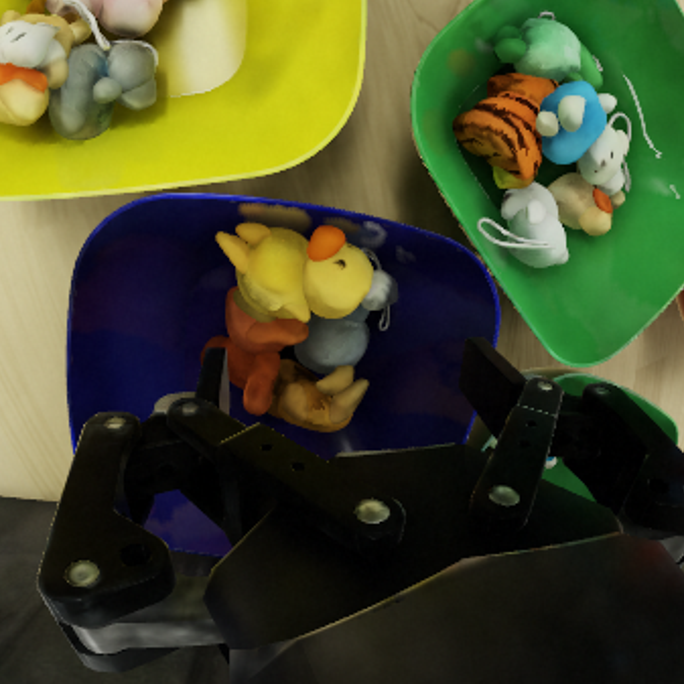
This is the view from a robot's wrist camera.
depth to the white plush animal near column 526, row 212 ... 9.2 inches
the surface at column 680, row 335/the yellow plush chick near column 272, row 262 farther from lens ... the surface at column 680, row 335
measured depth of the green plush turtle near column 563, row 59 ... 7.9 inches
the surface at column 376, row 258 z-depth ... 9.2 inches
